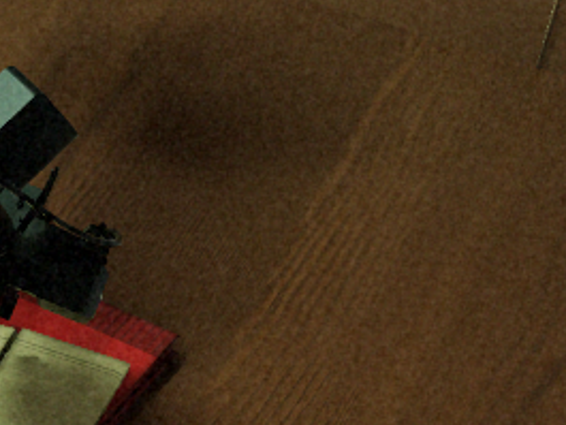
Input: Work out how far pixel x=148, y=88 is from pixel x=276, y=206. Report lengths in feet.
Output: 0.6 ft.
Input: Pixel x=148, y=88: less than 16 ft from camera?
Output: Yes.
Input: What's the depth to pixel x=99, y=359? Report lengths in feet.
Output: 10.8 ft.
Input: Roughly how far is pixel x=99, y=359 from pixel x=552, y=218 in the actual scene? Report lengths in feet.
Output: 1.4 ft.
